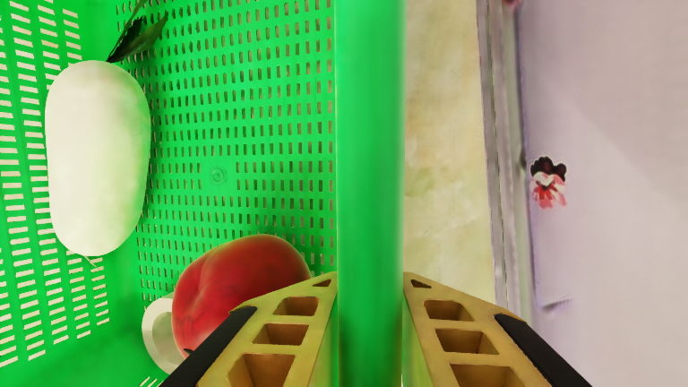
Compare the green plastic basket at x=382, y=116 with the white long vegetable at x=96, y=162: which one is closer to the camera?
The closer one is the green plastic basket.
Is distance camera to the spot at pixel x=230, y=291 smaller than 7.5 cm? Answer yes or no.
no
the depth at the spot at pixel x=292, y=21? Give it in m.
It's about 0.161 m away.
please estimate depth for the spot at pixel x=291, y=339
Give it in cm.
I'd estimate 6.5 cm.
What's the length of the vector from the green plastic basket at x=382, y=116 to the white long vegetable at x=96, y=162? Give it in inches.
7.5 in
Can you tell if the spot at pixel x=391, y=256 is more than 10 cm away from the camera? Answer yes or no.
no
